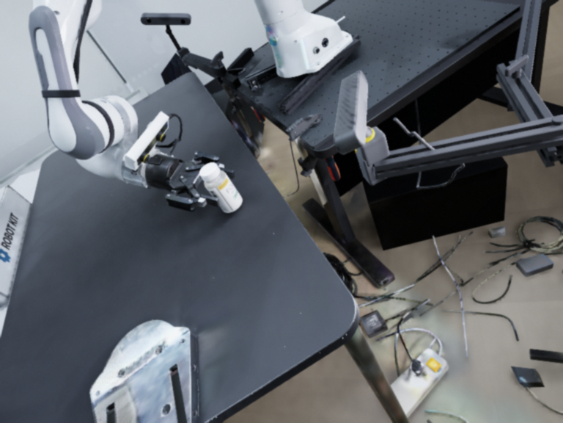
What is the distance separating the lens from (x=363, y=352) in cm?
63.1

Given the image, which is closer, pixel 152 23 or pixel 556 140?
pixel 556 140

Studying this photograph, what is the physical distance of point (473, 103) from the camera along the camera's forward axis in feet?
5.931

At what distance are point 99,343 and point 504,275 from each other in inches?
47.32

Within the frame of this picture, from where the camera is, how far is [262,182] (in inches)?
32.07

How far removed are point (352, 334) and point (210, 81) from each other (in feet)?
7.367

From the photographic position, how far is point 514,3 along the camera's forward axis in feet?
3.018

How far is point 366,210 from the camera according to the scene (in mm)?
1622

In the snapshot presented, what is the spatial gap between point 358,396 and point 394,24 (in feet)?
3.667

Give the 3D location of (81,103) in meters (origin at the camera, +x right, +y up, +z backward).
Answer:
(-0.364, 0.196, -0.670)

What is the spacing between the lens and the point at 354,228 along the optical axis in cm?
158.3

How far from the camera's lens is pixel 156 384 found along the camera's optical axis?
0.554 m

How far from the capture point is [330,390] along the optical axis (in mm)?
1186

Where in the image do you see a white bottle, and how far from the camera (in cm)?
(227, 201), 76.2 cm

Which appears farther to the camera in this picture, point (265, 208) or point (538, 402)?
point (538, 402)

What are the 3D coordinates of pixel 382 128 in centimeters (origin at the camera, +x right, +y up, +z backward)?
(34.7, 28.4, -126.6)

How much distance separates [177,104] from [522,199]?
1.307 m

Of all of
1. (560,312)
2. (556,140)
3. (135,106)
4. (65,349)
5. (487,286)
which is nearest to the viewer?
(556,140)
